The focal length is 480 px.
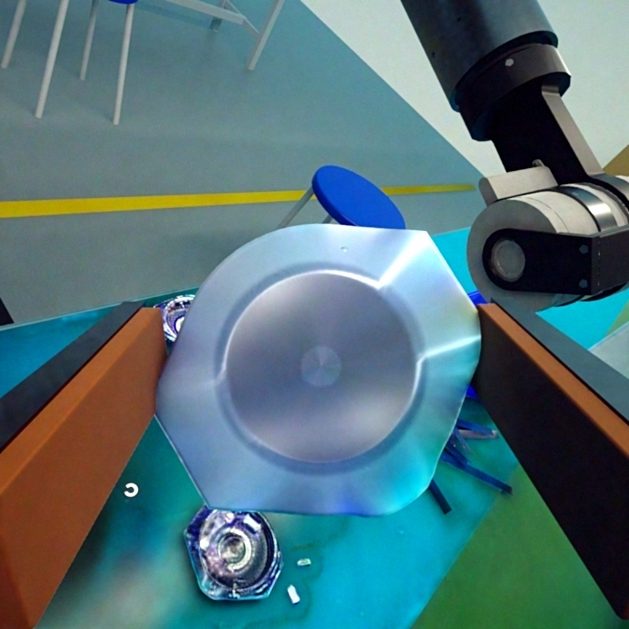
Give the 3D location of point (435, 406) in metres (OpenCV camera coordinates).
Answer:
(0.020, 0.015, 0.078)

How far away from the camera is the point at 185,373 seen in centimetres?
7.7

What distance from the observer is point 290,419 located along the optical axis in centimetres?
7.5

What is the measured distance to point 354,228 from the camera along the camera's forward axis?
8.3 centimetres

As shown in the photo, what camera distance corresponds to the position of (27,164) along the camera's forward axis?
144.8 cm

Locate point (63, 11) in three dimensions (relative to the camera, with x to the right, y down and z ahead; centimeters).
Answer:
(-75.8, -91.4, 143.9)

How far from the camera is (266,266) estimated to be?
0.259ft

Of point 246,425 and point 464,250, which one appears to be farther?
point 464,250

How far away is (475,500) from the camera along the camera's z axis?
0.385 meters

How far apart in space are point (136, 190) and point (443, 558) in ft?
5.237

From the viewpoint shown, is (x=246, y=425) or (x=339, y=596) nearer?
(x=246, y=425)

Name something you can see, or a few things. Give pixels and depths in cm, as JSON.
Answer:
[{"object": "narrow flat strip", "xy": [453, 460], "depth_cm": 39.9}]

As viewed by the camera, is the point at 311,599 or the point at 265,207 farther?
the point at 265,207

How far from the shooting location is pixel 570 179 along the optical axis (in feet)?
1.099

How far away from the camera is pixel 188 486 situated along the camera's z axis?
27.1 cm

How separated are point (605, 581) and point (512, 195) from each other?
31.7 cm

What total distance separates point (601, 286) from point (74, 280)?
1277mm

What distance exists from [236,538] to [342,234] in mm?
234
